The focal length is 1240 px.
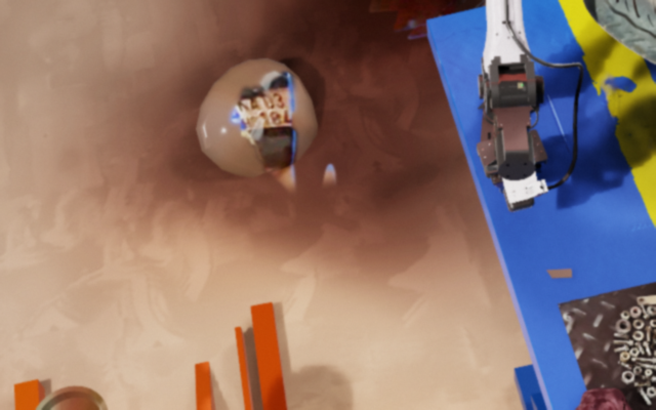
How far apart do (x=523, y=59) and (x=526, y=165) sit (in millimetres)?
158

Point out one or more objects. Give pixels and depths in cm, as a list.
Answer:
- black chequered mat [593, 346]: 192.7 cm

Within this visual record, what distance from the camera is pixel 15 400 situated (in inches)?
119.82

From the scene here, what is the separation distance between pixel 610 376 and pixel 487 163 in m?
0.385

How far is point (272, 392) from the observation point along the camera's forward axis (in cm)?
298.7

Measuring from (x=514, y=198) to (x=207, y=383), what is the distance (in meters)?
1.306

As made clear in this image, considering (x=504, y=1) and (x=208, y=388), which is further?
(x=208, y=388)

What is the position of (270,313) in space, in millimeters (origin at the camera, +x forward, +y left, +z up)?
(3111, 145, -271)

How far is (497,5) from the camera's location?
1849mm

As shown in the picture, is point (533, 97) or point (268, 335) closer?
point (533, 97)

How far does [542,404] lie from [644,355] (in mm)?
937

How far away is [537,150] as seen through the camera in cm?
199.4

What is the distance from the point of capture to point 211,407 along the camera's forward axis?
116.50 inches

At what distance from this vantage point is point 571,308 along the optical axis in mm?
1970

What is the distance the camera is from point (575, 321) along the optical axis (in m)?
1.956

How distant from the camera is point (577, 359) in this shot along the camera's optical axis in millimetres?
1919

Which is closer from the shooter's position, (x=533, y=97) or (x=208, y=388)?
(x=533, y=97)

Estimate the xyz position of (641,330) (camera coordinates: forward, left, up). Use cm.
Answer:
(193.4, -48.8, -19.6)
